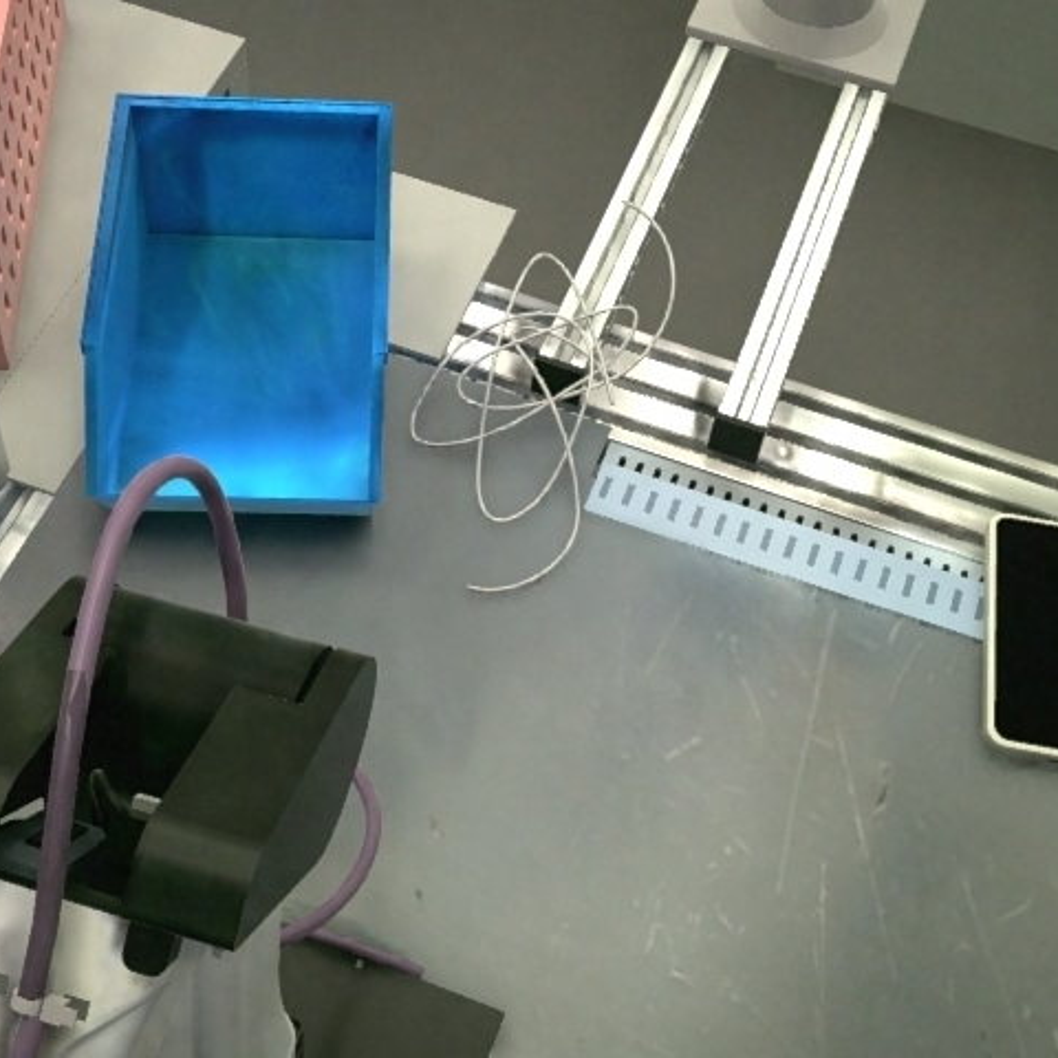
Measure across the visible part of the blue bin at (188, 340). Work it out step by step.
True size ≈ 16.2 cm
Edges: (86, 299), (387, 309)
Size in pixels = √((387 - 86)² + (309 - 299)²) = 301 px
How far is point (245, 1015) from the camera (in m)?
0.60
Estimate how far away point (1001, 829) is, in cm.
93.7
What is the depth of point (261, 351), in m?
1.09
